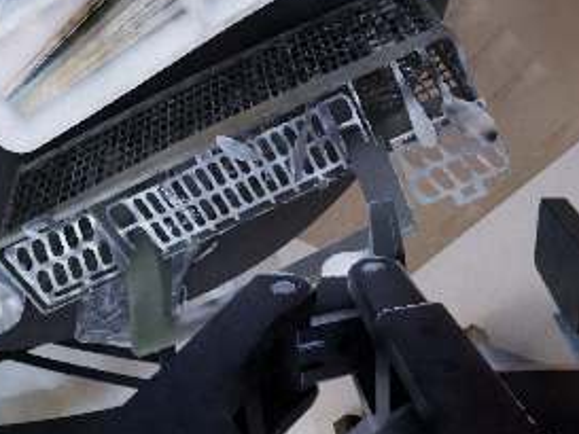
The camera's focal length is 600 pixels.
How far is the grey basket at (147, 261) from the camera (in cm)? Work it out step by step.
True size: about 45.8 cm
Edge pixels: (19, 288), (470, 75)
Size in pixels = sqrt((470 - 19)^2 + (288 - 75)^2) = 499 px
Depth = focal length * true size / size in pixels = 600 * 45.8 / 499 = 55.1 cm
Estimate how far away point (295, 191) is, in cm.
54.6
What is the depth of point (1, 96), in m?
0.564
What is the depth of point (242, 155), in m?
0.474
